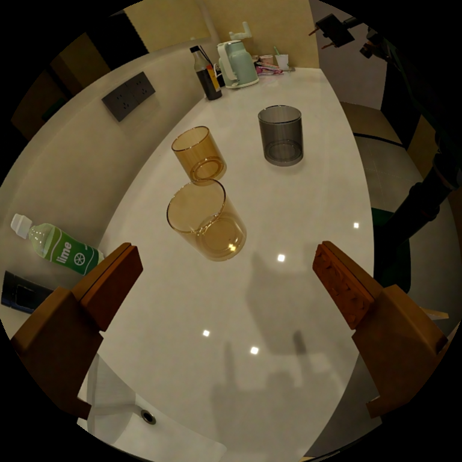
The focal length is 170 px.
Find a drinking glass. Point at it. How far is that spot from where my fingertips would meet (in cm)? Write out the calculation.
Where the fingertips would meet: at (226, 259), depth ~ 6.4 cm
Drinking glass: at (203, 231), depth ~ 15.9 cm
Ahead = object depth - fingertip depth = 15.9 - 6.4 = 9.5 cm
Right of the fingertips ~ -2.4 cm
Down from the fingertips ~ -1.1 cm
Total distance = sqrt(ahead**2 + right**2 + down**2) = sqrt(9.5**2 + (-2.4)**2 + (-1.1)**2) = 9.9 cm
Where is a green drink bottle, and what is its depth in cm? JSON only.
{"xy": [59, 252], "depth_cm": 20.2}
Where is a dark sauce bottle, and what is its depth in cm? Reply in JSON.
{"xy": [212, 88], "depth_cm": 49.2}
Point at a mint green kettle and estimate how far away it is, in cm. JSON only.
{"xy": [231, 71], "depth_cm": 45.3}
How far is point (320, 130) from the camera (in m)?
0.30
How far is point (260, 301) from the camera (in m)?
0.20
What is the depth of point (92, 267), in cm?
27.5
